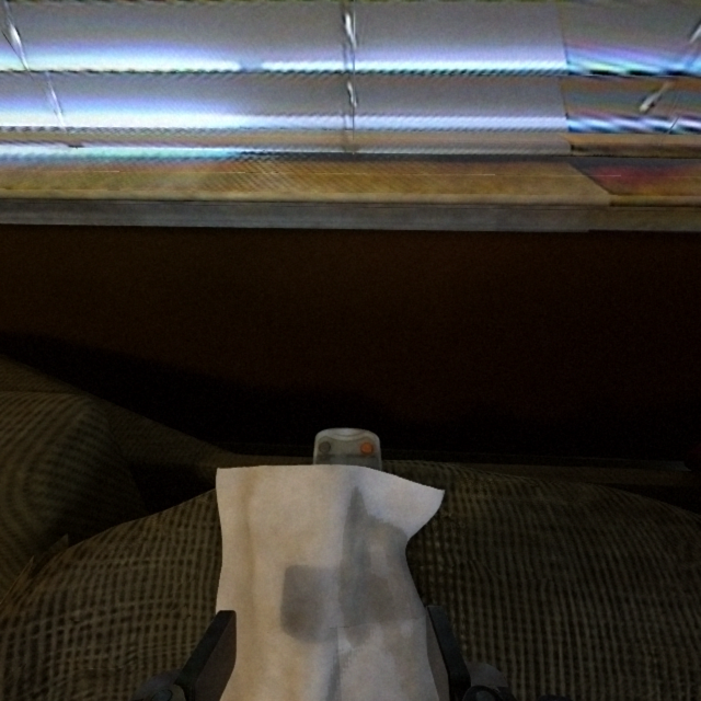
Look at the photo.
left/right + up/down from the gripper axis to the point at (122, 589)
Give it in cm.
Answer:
left: 12.9, down: 1.7
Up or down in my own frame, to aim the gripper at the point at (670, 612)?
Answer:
down
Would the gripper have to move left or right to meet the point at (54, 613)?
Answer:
left
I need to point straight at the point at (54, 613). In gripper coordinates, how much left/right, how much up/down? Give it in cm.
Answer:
left: 16.0, down: 2.4
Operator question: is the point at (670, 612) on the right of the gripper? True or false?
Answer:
True
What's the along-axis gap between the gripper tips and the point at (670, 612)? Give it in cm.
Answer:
3.7
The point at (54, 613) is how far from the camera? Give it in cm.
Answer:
18.5
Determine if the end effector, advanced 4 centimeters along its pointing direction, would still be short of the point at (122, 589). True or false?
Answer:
True
